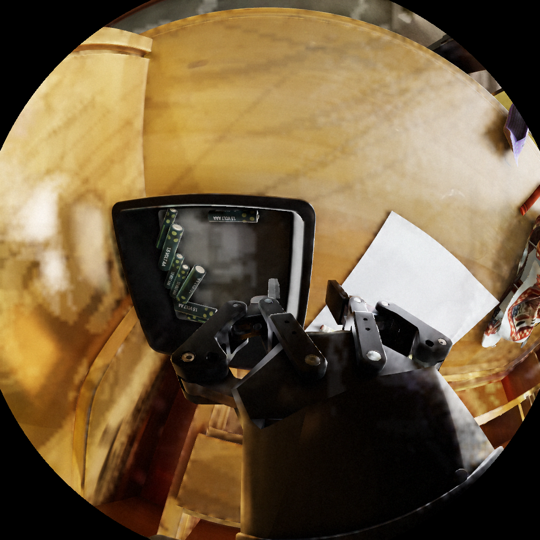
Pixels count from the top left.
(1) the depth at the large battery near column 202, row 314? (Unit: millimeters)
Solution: 210mm
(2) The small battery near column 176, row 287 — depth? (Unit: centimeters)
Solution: 20.2cm
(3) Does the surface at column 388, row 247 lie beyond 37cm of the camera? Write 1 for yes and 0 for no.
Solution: 0
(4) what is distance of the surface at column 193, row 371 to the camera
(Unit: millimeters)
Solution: 67mm
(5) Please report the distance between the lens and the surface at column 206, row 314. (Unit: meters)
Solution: 0.210m
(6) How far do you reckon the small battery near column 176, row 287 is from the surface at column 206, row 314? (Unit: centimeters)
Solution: 4.4cm
